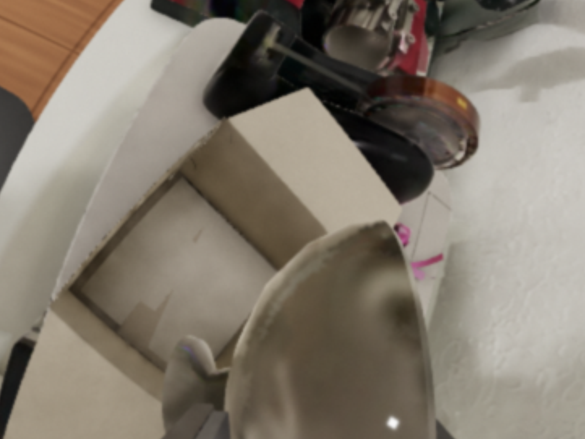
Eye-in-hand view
[request] So which is further, the open cardboard box located at (294, 172) or point (294, 344)?
A. point (294, 344) B. the open cardboard box located at (294, 172)
[reply] B
[request] I need the actual distance from the open cardboard box located at (294, 172) to the smoky goblet located at (300, 438), not the on-screen one.
A. 0.056m B. 0.138m C. 0.088m D. 0.035m
[reply] B
[request] Camera-to-point (169, 151) range?
A. 0.245m B. 0.169m
[reply] A
[request] Could you check if the smoky goblet located at (300, 438) is closer to the camera than 0.07m?
A. No B. Yes
[reply] B
